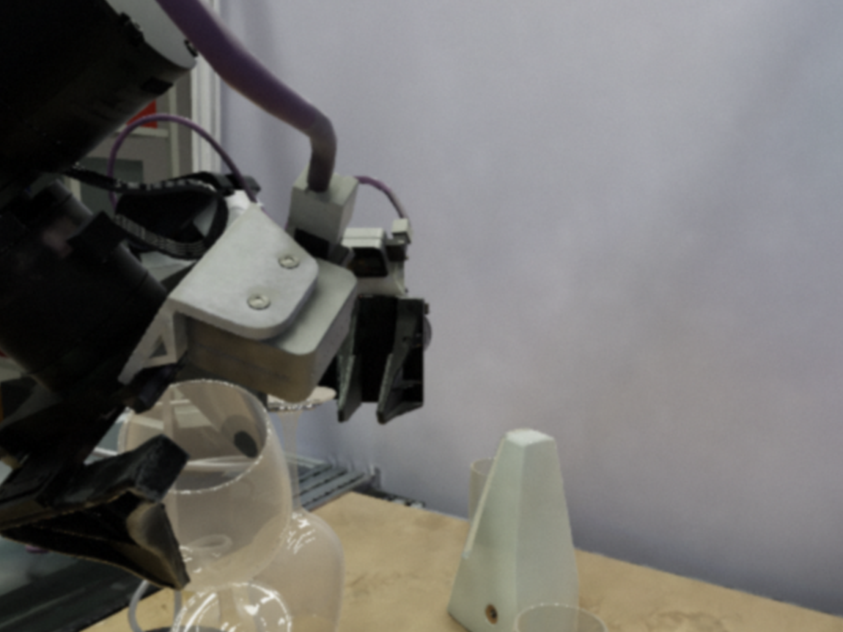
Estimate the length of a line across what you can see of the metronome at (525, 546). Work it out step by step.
Actual size ≈ 10.2 cm
Edge pixels: (476, 528), (577, 566)
Size in the image = √((577 - 476)² + (566 - 528)²) = 108 px
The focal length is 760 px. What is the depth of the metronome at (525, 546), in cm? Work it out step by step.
Distance = focal length · actual size / size in the image = 760 · 10.2 / 108 = 71.8 cm
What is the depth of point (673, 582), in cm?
86.2
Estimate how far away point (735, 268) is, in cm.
84.9
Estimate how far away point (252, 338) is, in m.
0.22
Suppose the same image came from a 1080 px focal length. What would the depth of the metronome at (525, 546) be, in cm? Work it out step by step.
Distance = focal length · actual size / size in the image = 1080 · 10.2 / 108 = 102.0 cm
